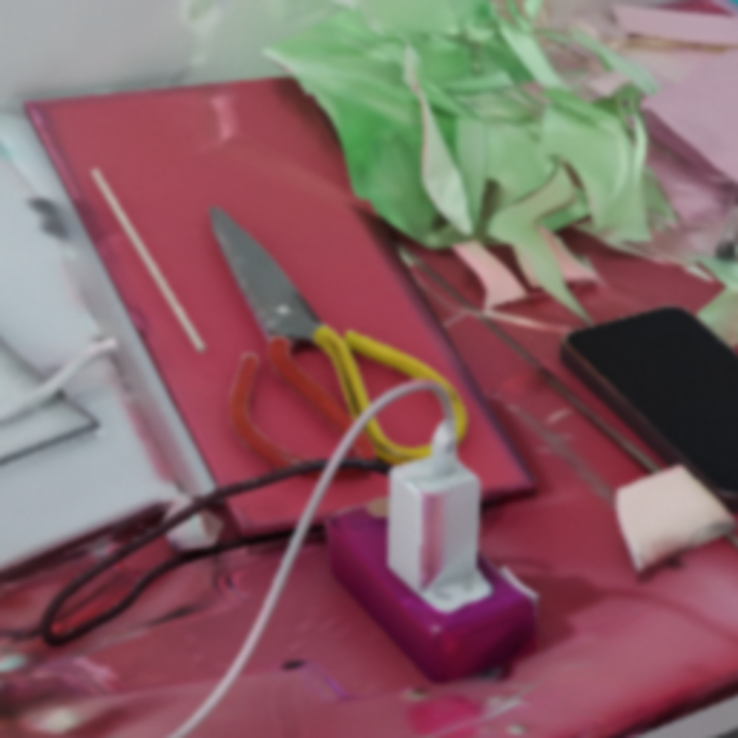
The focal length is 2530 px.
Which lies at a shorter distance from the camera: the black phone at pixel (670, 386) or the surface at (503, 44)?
The black phone at pixel (670, 386).

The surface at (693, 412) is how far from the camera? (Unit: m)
Approx. 1.27 meters.

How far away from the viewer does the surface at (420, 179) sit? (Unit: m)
Approx. 1.43 meters.

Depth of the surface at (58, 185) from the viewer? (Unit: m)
Approx. 1.42 meters.

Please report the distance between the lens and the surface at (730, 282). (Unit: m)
Approx. 1.40 meters.

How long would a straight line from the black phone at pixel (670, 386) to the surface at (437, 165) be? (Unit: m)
Approx. 0.19 meters.

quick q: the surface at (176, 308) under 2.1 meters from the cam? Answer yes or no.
Yes.

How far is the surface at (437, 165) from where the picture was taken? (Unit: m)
Approx. 1.39 meters.

